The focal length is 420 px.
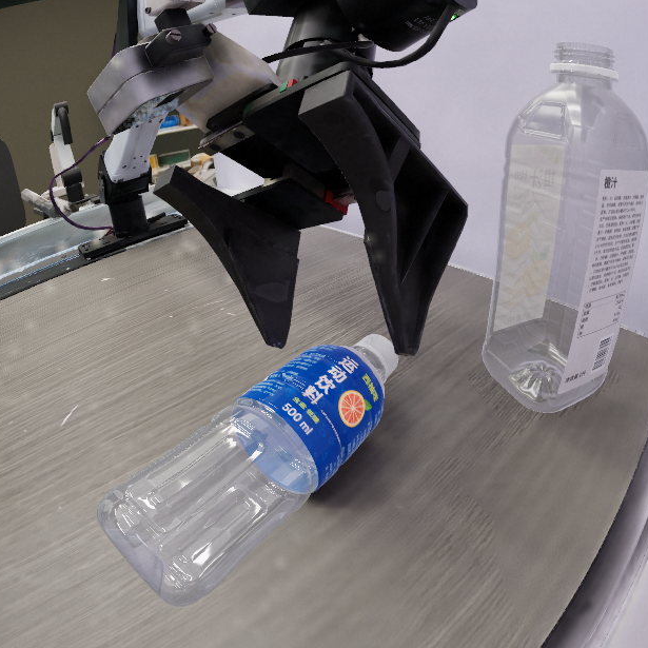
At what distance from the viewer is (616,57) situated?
0.30 metres

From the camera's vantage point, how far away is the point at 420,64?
0.48 metres

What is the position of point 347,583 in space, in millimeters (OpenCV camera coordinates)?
(11, 123, 173)

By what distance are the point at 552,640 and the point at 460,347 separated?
23.5 cm

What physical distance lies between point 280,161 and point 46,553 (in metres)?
0.26

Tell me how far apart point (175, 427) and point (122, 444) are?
40 mm

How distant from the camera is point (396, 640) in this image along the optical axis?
0.476 feet

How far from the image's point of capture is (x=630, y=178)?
0.18 m

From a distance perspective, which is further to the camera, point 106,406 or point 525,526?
point 106,406

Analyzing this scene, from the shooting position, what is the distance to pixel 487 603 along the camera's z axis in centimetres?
15.4

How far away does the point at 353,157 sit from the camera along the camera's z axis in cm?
14.6

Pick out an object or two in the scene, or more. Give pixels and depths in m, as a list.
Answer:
- clear bottle [269, 449]: 0.177 m

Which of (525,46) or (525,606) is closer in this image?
(525,606)

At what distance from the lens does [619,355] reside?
30.1 cm

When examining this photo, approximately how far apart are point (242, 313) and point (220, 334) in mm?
41

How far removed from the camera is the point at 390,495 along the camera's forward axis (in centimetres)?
21.7

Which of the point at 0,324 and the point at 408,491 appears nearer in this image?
the point at 408,491

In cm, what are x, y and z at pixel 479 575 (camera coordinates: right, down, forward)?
(7.5, 12.2, 16.7)
